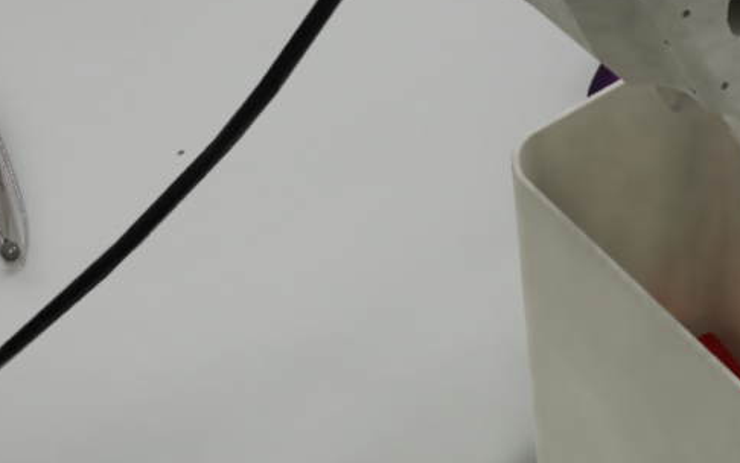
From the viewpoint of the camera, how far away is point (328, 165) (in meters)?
0.751

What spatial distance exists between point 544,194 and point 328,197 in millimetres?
133

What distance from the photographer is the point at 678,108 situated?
0.579 metres

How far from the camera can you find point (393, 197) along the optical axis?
743 mm

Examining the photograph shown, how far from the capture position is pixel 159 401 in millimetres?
702

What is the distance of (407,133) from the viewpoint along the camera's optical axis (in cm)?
75.8

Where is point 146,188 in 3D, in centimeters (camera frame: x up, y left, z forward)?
(1.1, 5.7, 74.9)

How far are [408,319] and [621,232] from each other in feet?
0.284

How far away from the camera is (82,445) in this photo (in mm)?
694

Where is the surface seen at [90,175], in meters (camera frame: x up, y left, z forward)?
(0.014, 0.071, 0.752)

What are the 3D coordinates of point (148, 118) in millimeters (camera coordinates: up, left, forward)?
(29, 57, 765)

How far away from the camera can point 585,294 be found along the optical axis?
23.52 inches

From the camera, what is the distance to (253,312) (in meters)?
0.719

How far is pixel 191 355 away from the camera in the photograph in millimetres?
711

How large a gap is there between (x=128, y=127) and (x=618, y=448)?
196mm

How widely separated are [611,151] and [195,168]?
0.136 metres
